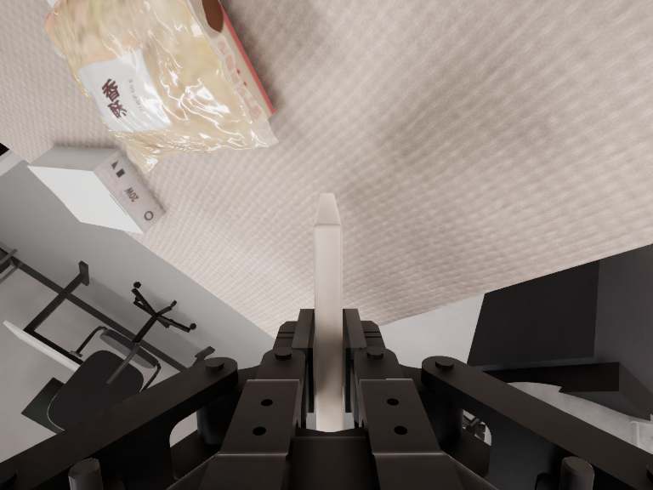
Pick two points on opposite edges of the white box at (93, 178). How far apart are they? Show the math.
Physical span: about 14.5 cm
Edges: (62, 146), (145, 233)
Span in pixels = sqrt((145 - 62)^2 + (233 - 146)^2) = 120 px
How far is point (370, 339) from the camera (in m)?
0.14
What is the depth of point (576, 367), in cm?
36.0
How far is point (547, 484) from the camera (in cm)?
7.7
